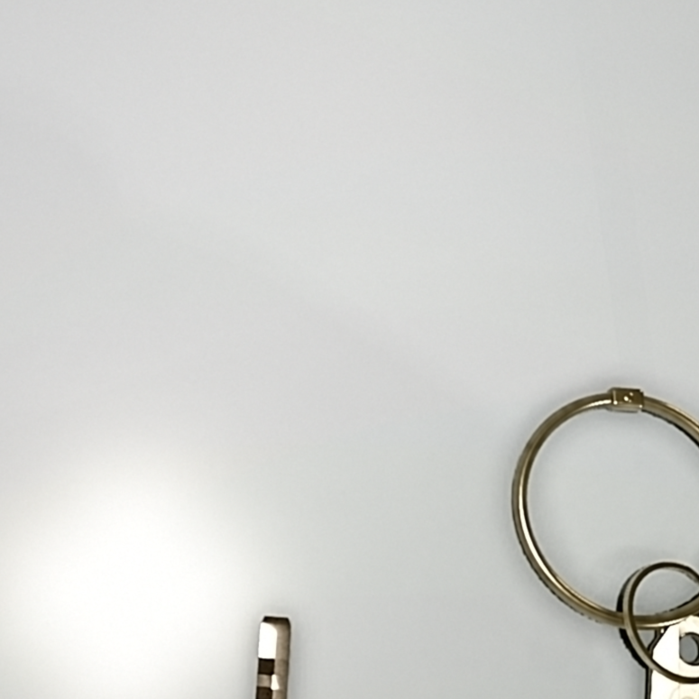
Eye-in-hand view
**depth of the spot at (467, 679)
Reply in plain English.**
Looking through the camera, the spot at (467, 679) is about 16.2 centimetres away.

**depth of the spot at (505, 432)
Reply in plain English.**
Looking through the camera, the spot at (505, 432) is about 17.3 centimetres away.

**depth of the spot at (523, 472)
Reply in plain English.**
Looking through the camera, the spot at (523, 472) is about 16.8 centimetres away.

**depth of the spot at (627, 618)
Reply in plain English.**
Looking through the camera, the spot at (627, 618) is about 16.1 centimetres away.

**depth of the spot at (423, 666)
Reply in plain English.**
Looking through the camera, the spot at (423, 666) is about 16.2 centimetres away.

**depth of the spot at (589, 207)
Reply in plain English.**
Looking through the camera, the spot at (589, 207) is about 18.6 centimetres away.

